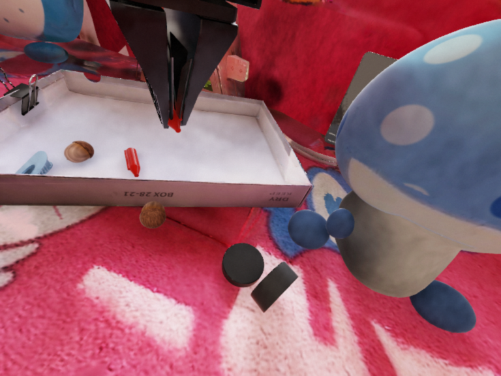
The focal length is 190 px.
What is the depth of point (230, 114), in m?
0.333
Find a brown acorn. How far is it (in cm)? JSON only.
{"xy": [151, 215], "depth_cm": 14.3}
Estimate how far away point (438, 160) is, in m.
0.086
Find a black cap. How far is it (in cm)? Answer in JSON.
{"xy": [266, 297], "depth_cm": 11.3}
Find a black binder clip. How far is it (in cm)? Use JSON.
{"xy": [28, 96], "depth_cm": 19.8}
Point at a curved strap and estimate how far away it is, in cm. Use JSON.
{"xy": [333, 162], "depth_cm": 27.2}
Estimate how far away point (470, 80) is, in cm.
7.9
